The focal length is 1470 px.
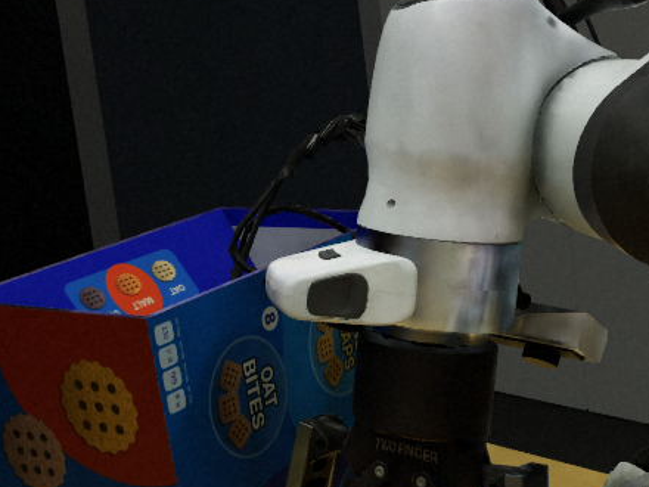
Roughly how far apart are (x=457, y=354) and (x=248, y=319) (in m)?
0.15

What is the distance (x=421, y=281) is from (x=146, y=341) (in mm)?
155

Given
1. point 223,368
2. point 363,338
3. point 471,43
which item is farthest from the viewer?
point 223,368

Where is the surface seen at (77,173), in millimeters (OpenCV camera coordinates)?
(-451, -128, 2678)

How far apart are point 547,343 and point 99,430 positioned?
255 millimetres

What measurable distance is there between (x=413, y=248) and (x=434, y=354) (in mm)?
56

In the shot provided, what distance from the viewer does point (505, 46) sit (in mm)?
731

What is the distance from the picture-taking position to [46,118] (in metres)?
2.62

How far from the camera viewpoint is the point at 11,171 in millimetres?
2586

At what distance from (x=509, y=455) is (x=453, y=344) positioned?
41.9 cm

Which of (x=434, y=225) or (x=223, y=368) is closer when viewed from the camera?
(x=434, y=225)

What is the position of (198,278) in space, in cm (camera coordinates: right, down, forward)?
(-8.7, 2.4, 100.9)

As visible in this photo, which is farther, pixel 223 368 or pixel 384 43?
pixel 223 368

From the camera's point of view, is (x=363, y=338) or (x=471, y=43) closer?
(x=471, y=43)

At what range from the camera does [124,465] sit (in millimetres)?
826

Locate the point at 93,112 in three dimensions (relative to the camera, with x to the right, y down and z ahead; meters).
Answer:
(-0.424, -0.240, 2.687)

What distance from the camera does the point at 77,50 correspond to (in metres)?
2.65

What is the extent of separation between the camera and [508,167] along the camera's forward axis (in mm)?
742

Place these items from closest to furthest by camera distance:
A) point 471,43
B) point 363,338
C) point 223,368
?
point 471,43 < point 363,338 < point 223,368

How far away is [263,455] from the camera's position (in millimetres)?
864

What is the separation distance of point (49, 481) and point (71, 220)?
1.84m

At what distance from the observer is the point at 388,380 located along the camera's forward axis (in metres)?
0.76

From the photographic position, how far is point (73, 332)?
0.82 m
